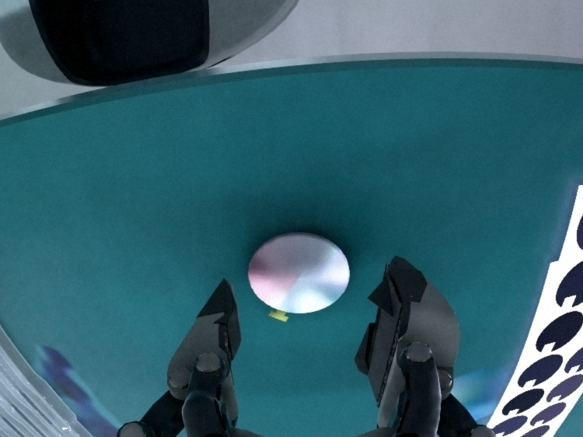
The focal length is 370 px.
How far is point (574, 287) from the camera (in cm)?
17.3
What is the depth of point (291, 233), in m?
0.157
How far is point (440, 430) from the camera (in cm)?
9.7
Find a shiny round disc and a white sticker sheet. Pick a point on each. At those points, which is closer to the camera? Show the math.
Shiny round disc: at (282, 282), depth ≈ 16.6 cm
White sticker sheet: at (532, 398), depth ≈ 22.5 cm
Compare the depths: 16.6 < 22.5
Closer to the camera: shiny round disc
